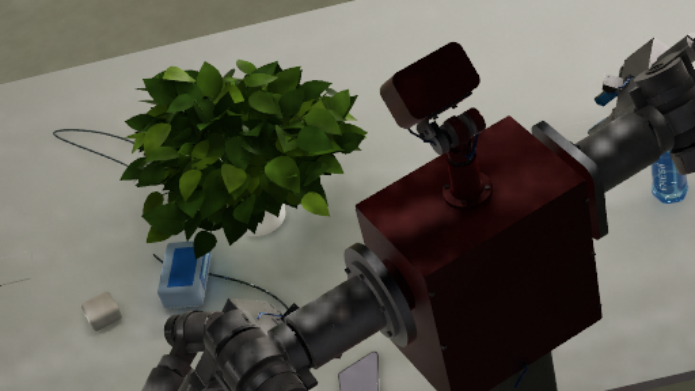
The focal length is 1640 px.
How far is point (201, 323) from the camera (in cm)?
241.8
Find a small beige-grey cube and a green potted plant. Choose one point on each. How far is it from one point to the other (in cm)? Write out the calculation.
Small beige-grey cube: at (99, 315), depth ≈ 308.0 cm
Green potted plant: at (269, 164), depth ≈ 293.6 cm
Gap across the image ≈ 42.9 cm
Depth gap = 308.0 − 293.6 = 14.4 cm
Straight-line distance = √(gap across the image² + depth gap²) = √(42.9² + 14.4²) = 45.3 cm
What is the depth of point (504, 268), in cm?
220.0
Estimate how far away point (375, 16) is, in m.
3.61
